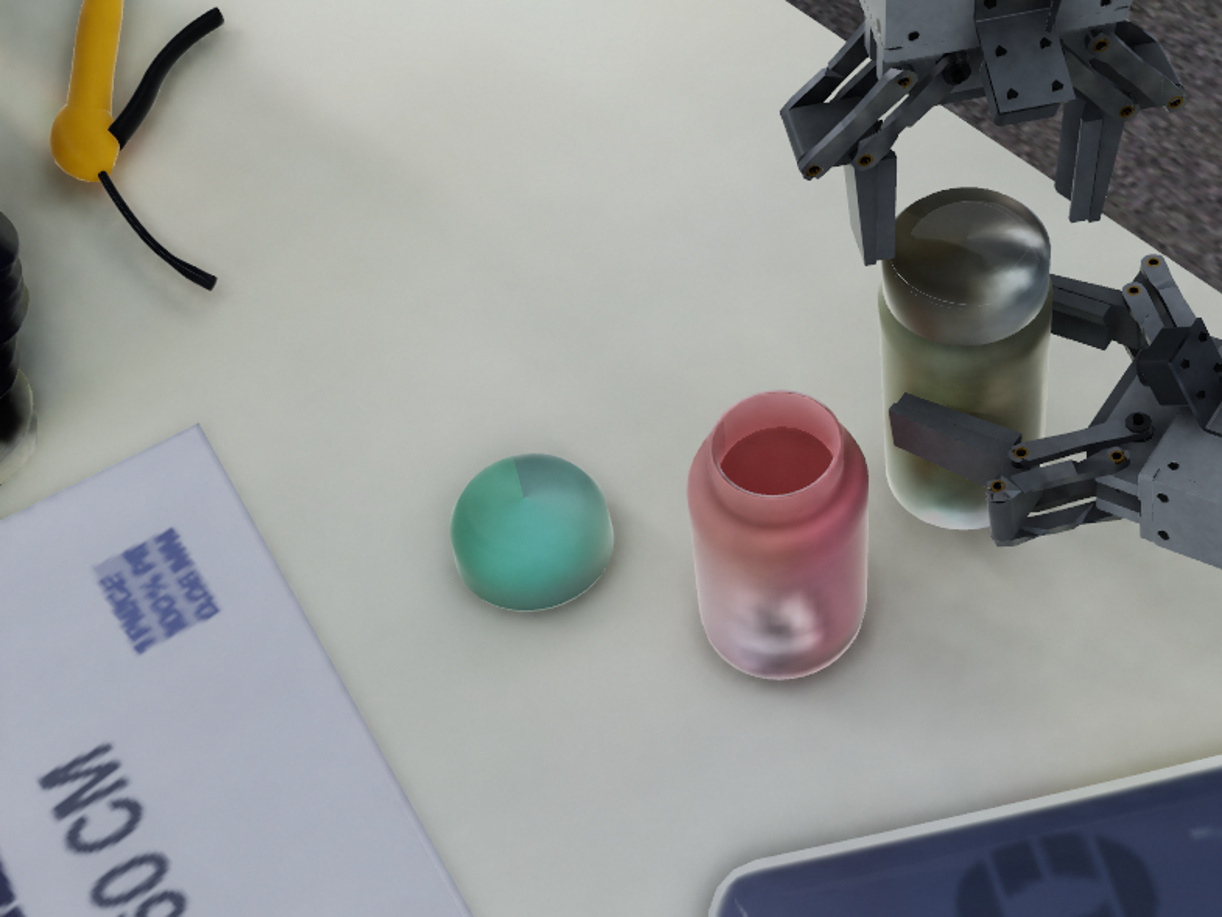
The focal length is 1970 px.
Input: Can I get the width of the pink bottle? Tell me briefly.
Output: Best guess: 0.075 m.
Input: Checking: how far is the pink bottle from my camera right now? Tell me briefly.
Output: That's 0.868 m.
